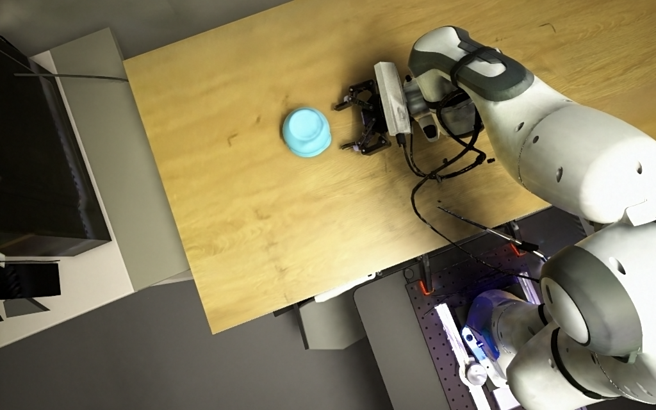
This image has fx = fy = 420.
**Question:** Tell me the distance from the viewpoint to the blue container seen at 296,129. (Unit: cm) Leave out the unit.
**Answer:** 86.4

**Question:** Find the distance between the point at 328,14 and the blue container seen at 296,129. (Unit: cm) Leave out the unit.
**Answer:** 31.3

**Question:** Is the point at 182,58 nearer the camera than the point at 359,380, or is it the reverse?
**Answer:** point at 182,58

